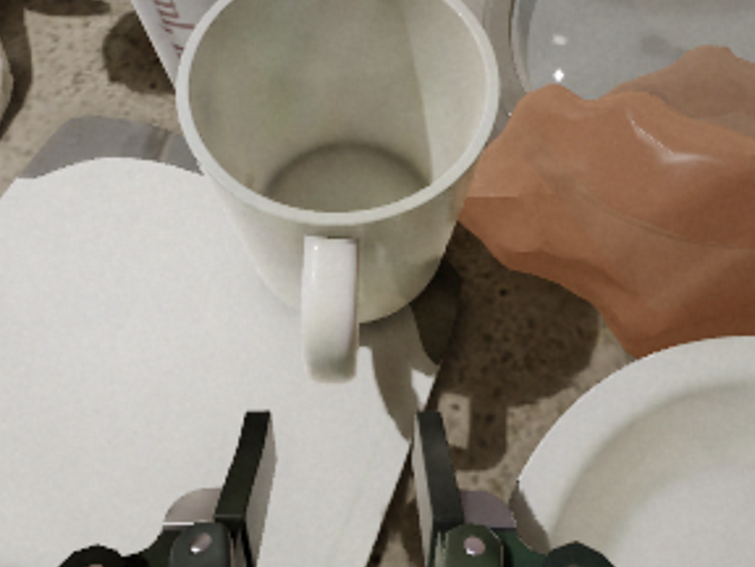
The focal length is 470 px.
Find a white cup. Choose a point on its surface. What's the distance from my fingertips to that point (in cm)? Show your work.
Where the fingertips would meet: at (344, 436), depth ≈ 14.1 cm
White cup: at (368, 166), depth ≈ 22.8 cm
Forward = object depth - fingertip depth = 22.8 - 14.1 = 8.7 cm
Right of the fingertips ≈ 0.9 cm
Down from the fingertips ≈ -11.0 cm
Distance = sqrt(forward^2 + right^2 + down^2) = sqrt(8.7^2 + 0.9^2 + (-11.0)^2) = 14.1 cm
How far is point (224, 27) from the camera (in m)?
0.14
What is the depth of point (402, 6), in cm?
15.4
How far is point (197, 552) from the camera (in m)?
0.09
